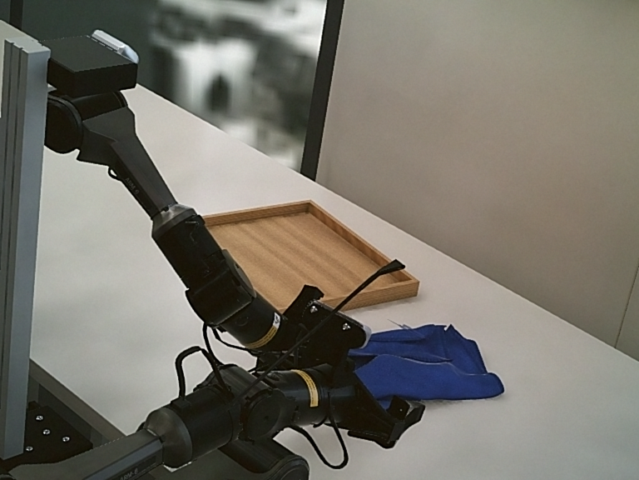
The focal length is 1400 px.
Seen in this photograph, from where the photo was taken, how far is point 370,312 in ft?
6.589

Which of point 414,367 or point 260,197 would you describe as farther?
point 260,197

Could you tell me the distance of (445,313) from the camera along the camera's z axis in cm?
204.0

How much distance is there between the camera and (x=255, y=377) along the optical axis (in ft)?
4.365

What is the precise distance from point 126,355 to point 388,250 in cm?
54.8

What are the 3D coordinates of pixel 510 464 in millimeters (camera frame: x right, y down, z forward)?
(234, 275, 1714)

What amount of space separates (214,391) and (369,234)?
0.974 meters

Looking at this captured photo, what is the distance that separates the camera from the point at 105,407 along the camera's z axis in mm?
1694

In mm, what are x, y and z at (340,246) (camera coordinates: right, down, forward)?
(33, 10, 2171)

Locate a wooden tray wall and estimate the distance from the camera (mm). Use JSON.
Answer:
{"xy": [367, 251], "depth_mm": 2149}

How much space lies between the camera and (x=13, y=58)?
135.3 cm

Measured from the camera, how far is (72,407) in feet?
5.644

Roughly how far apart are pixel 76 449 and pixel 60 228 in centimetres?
59.3

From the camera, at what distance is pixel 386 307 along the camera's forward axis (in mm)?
2031

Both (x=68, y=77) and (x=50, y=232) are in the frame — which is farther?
(x=50, y=232)

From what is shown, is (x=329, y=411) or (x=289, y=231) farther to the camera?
(x=289, y=231)

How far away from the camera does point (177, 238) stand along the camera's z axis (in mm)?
1529

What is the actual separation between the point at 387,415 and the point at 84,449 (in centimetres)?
38.4
